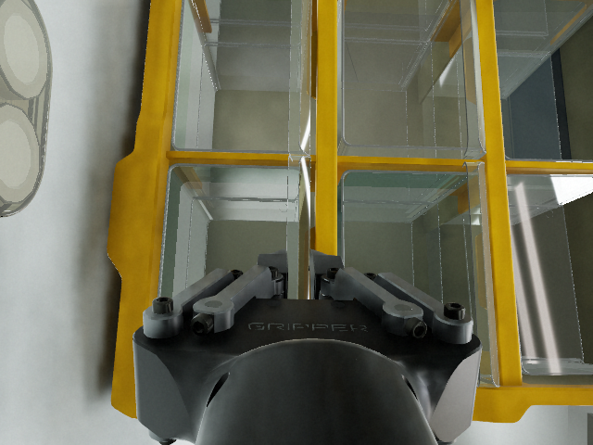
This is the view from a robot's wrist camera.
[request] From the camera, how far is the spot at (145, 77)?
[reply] 10.0 in
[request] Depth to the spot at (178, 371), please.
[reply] 4.2 in
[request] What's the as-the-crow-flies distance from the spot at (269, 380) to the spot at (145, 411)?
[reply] 2.1 in
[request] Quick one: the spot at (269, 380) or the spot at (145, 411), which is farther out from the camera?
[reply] the spot at (145, 411)
